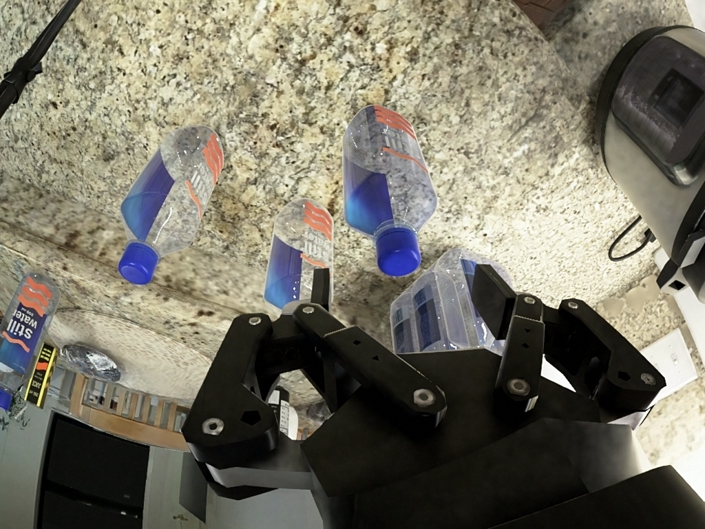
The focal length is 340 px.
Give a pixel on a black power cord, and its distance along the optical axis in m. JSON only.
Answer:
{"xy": [648, 237], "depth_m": 0.432}

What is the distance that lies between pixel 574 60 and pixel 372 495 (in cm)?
39.6

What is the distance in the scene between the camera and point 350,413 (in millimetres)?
79

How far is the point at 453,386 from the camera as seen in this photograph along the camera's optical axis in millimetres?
84

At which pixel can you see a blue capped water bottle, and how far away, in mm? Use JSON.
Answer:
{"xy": [188, 177], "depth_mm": 255}

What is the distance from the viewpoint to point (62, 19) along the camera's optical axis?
0.064 meters

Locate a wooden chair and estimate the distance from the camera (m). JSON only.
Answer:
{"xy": [153, 432], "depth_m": 0.856}

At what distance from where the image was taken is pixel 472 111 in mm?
311

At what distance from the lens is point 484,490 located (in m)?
0.037

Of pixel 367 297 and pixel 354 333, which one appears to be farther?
pixel 367 297

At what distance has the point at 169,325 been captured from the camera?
1.308 ft

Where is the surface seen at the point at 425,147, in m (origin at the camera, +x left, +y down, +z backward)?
(-0.080, -0.128, -0.347)

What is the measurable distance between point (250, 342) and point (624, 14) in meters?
0.434

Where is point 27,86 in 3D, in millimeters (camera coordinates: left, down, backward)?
(385, -211, -222)

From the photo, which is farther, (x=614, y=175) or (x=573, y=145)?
(x=573, y=145)

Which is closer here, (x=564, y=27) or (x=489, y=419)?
(x=489, y=419)

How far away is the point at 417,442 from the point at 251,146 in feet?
1.120

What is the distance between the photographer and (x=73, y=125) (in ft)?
0.918

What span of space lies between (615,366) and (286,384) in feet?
1.833

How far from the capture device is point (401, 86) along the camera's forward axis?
0.292m
